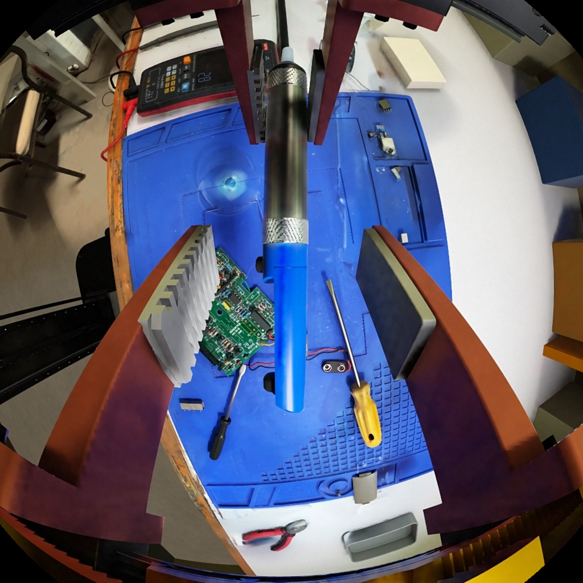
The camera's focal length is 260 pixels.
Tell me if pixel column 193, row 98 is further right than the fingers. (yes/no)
no
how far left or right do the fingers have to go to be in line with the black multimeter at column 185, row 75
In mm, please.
left: 93 mm
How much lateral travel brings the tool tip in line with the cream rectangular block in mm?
right: 143 mm
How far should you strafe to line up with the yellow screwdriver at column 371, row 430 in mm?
right: 77 mm
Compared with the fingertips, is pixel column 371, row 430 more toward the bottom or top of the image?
bottom
